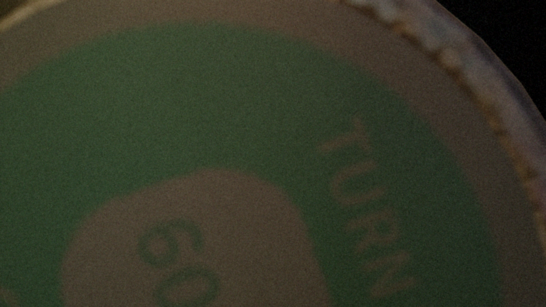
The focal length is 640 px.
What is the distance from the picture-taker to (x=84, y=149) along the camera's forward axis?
66 millimetres

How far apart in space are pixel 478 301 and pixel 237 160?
3.0cm

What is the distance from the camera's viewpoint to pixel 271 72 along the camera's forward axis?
6.7cm

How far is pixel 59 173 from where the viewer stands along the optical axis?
0.217 feet

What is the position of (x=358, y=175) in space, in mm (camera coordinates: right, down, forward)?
(9, 2, 67)

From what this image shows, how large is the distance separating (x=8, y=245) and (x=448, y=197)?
0.152ft

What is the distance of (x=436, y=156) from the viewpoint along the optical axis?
0.067 metres

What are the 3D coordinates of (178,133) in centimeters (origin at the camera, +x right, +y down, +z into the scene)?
(-1.0, -0.2, 6.6)

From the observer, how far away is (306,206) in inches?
2.63

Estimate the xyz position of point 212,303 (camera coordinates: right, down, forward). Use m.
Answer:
(-0.006, 0.016, 0.067)

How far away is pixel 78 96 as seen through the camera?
6.6cm

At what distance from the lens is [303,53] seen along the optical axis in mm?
67

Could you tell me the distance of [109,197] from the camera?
66mm

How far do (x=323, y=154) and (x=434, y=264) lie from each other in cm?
1.7

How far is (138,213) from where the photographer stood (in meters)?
0.066

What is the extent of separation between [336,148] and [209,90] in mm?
15

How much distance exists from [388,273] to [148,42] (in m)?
0.035
